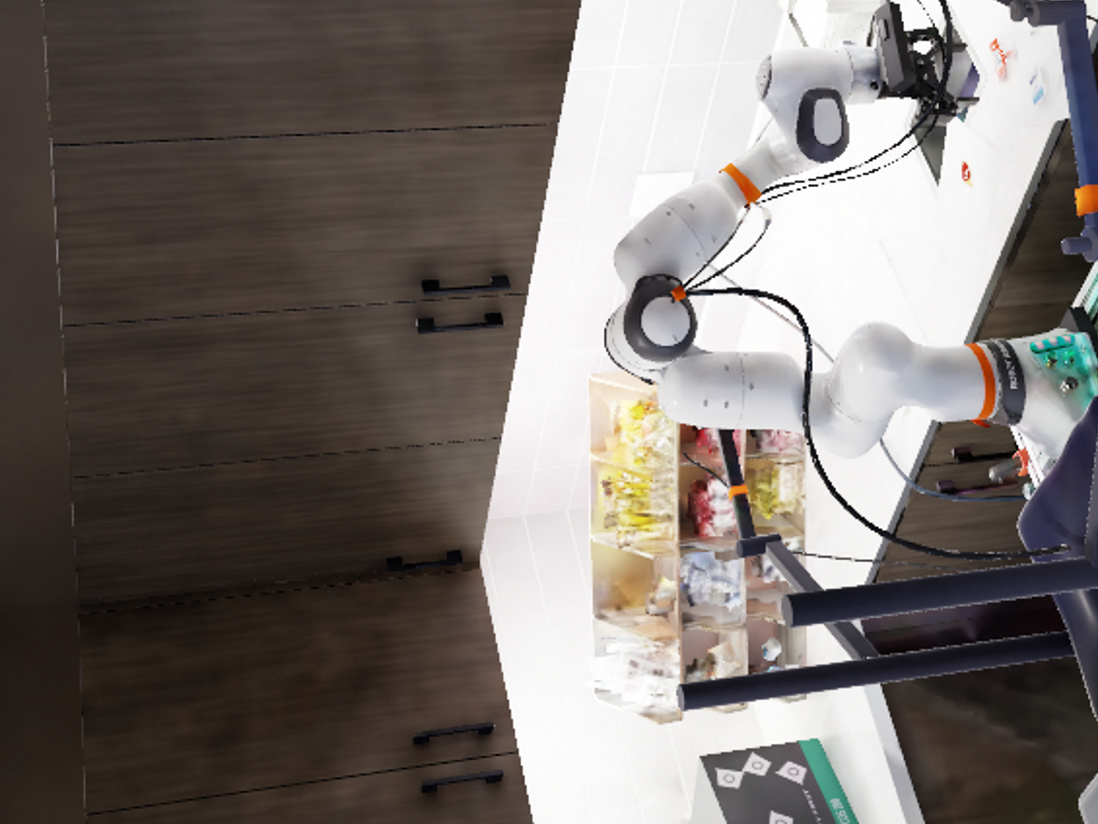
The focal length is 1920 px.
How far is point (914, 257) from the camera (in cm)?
330.6
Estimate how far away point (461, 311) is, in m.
3.424
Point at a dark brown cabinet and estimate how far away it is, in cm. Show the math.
Location: (412, 504)
Endpoints: (76, 541), (489, 502)
Size in pixels = √((489 - 76)² + (541 - 502)²) = 415 px
Real size ≈ 78.7 cm
Distance = focal length × real size / size in pixels = 1920 × 78.7 / 415 = 364.1 cm
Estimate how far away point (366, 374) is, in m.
3.477
